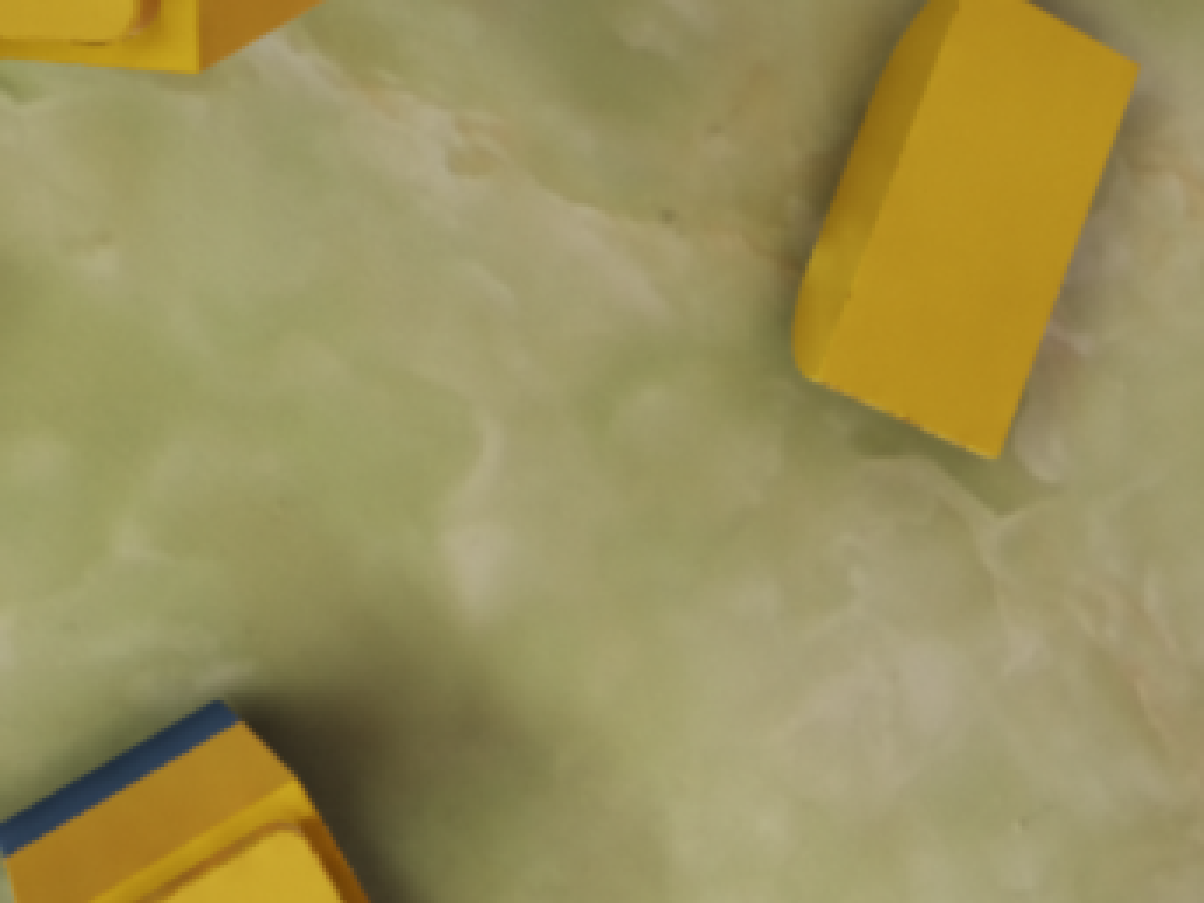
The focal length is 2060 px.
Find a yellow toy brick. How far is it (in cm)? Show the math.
Pixel: (992, 64)
Edge pixels: (884, 412), (1033, 4)
Span in the image = sqrt((1033 - 884)^2 + (412 - 4)^2) = 434 px
Real span: about 6.4 cm
Depth = focal length * real span / span in the image = 2060 * 6.4 / 434 = 30.4 cm
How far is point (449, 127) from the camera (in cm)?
28.9
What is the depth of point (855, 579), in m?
0.320
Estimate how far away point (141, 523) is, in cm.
27.3
